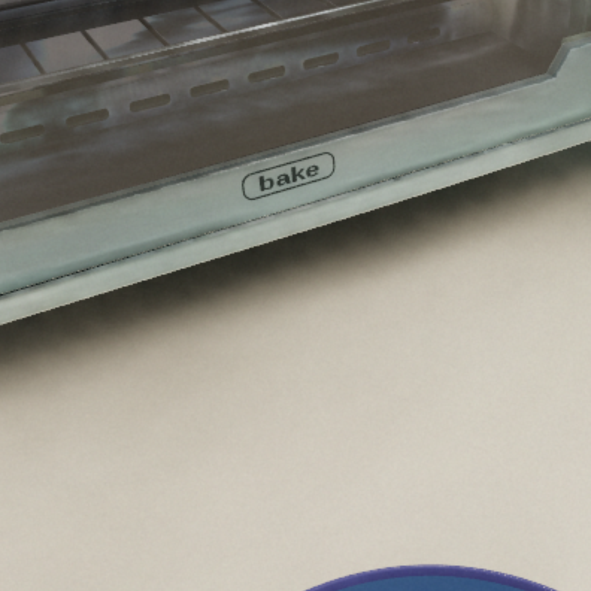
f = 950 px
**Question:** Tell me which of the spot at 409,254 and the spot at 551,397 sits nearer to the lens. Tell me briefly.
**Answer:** The spot at 551,397, it seems.

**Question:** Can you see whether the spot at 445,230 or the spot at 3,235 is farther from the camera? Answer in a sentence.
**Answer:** The spot at 445,230 sits farther back.

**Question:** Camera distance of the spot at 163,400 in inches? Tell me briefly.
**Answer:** About 11.8 inches from the camera.

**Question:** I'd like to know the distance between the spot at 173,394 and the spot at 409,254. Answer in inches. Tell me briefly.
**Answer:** Roughly 4.2 inches in a straight line.

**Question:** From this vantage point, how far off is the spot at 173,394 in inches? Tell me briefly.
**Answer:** Close to 11.9 inches.

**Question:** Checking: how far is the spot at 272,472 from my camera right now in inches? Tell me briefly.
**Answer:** Roughly 10.7 inches.

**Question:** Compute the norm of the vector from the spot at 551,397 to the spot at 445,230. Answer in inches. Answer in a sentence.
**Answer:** The distance is about 4.0 inches.

